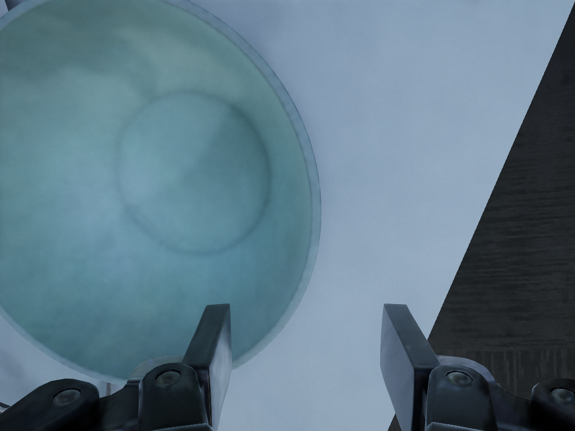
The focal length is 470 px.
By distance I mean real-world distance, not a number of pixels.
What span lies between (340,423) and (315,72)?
18.8 cm

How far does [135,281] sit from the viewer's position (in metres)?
0.235

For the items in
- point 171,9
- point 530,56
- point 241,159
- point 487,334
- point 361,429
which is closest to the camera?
point 171,9

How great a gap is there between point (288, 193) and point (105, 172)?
0.099m

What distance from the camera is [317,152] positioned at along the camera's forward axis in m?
0.228

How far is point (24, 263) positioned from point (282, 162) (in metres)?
0.123

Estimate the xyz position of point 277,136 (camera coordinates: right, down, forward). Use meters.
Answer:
(-0.004, -0.035, 0.209)

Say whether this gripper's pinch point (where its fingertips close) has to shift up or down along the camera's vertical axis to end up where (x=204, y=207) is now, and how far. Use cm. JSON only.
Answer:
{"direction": "up", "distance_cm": 3.9}

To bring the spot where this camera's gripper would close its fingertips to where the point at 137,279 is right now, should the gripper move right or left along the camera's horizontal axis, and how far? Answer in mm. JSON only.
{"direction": "left", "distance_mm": 81}

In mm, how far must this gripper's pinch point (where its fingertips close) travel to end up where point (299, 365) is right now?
124

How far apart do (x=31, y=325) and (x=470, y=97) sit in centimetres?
21.3

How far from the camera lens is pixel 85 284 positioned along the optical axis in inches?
8.81

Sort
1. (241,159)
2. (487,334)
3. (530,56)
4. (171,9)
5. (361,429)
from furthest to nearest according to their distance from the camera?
(487,334) → (361,429) → (241,159) → (530,56) → (171,9)

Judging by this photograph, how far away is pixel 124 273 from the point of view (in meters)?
0.236

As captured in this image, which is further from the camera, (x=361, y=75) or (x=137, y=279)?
(x=137, y=279)

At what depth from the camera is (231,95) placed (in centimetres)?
21.9

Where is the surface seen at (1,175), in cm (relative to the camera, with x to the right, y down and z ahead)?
(-12.4, -1.7, 20.4)

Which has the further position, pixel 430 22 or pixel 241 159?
pixel 241 159

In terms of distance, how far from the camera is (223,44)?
0.173 meters

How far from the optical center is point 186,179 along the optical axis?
24.2cm

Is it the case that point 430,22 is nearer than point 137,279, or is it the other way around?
point 430,22

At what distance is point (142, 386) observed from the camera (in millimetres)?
94

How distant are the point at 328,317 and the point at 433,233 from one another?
7.0 centimetres

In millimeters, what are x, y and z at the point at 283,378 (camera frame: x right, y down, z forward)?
(-2, 91, 263)

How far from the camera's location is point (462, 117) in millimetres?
211

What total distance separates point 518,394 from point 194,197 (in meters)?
0.890

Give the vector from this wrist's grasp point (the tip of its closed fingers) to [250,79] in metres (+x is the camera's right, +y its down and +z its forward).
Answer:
(-0.021, -0.091, 0.047)
